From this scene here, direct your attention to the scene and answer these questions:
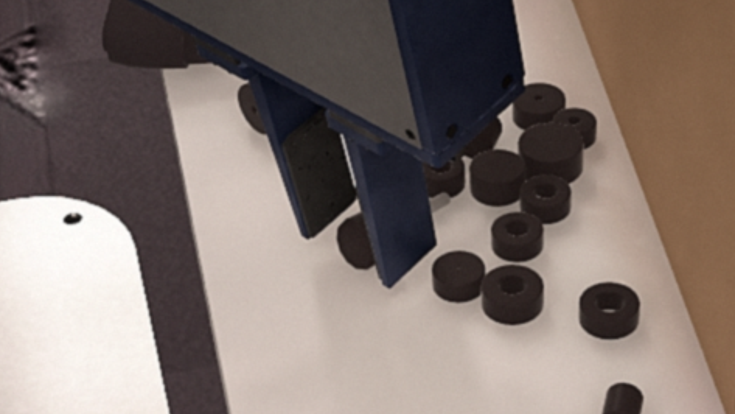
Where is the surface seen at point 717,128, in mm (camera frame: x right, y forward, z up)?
(114, 661, 26)

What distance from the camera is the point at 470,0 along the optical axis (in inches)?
23.94

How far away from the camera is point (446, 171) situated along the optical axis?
0.79 m

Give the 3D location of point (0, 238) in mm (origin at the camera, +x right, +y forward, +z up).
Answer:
(-244, 1339, -21)

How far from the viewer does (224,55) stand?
69.9 centimetres

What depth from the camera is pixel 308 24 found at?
0.63 m

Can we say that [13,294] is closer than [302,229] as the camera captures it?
No

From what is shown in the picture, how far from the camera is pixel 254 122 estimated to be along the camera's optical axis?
832 mm

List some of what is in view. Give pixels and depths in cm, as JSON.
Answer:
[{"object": "thick black ring", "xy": [552, 207], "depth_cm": 77.3}, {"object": "black cylinder", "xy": [628, 396], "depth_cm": 68.7}]

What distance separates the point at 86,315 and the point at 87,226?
8.8 centimetres

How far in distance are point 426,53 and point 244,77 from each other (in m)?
0.11

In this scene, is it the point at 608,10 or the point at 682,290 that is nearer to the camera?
the point at 682,290

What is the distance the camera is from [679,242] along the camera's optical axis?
73.6 cm

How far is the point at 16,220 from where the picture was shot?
4.438ft

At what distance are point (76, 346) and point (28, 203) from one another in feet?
0.50

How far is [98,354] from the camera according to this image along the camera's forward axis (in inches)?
49.09

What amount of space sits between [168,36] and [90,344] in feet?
1.44

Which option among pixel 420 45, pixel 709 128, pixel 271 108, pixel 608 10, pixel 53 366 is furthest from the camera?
pixel 53 366
